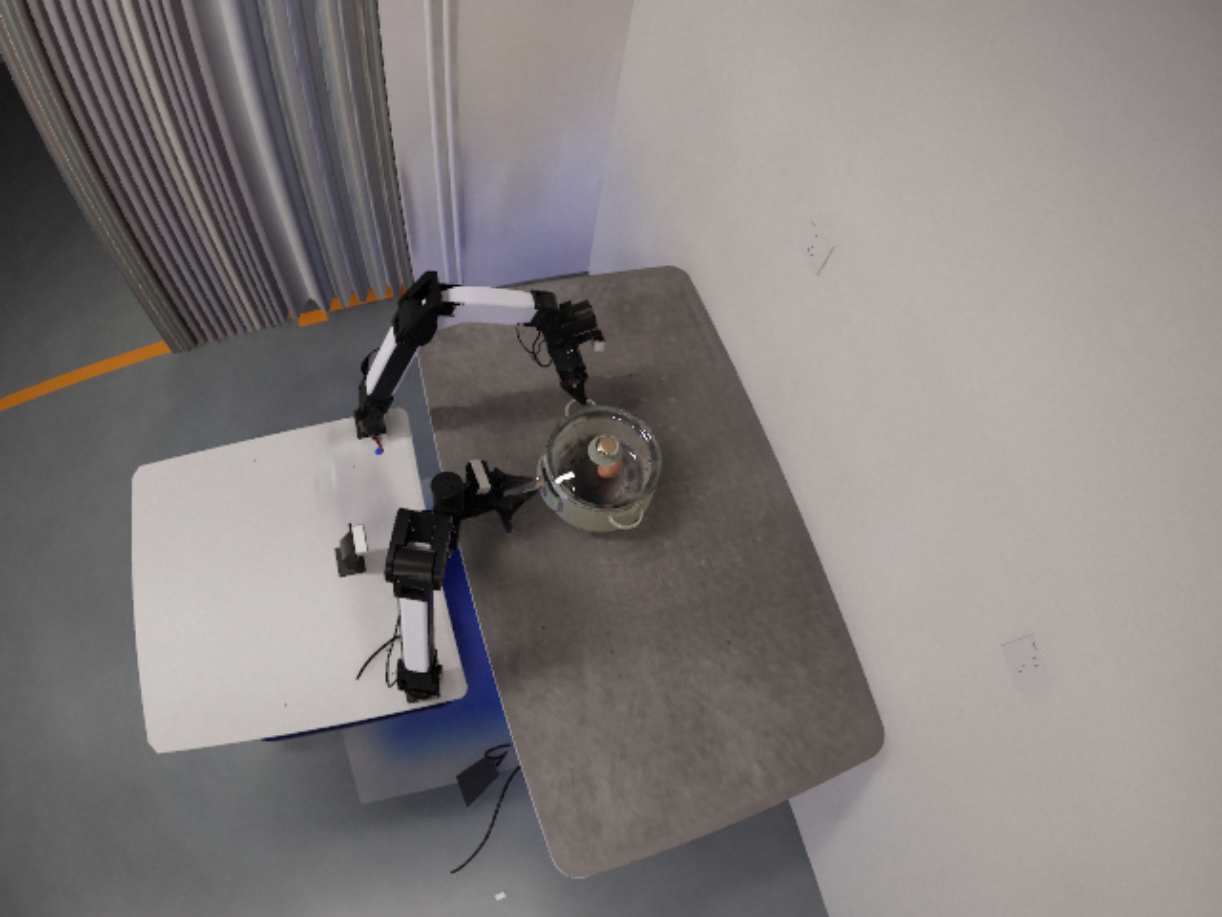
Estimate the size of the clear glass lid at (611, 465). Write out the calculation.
Actual size: about 23.4 cm
Edge pixels: (564, 418), (644, 498)
Size in the image = sqrt((644 - 564)^2 + (498 - 418)^2) = 113 px
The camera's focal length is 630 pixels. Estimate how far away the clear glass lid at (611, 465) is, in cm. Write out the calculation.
Distance from the camera = focal length * actual size / size in the image = 630 * 23.4 / 113 = 130.5 cm
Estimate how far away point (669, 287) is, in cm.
168.2
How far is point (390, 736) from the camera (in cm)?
174.7
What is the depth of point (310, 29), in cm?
134.1
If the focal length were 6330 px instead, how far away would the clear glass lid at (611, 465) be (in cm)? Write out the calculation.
Distance from the camera = focal length * actual size / size in the image = 6330 * 23.4 / 113 = 1310.8 cm
